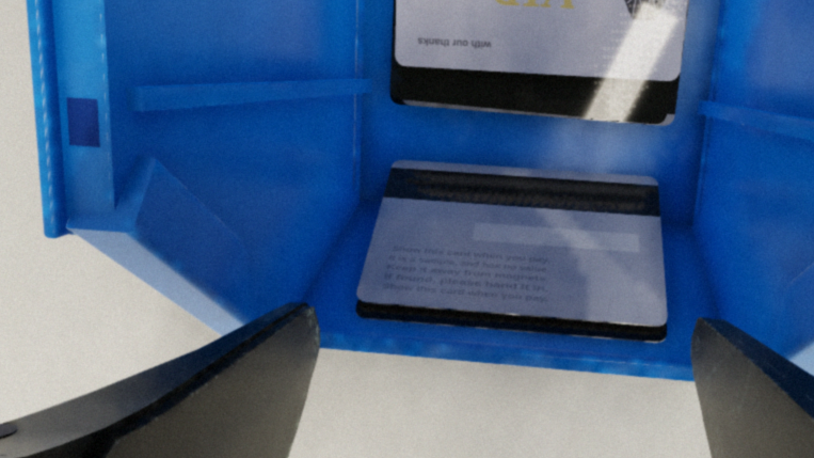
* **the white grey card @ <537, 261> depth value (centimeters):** 19
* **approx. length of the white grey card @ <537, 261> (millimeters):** 85
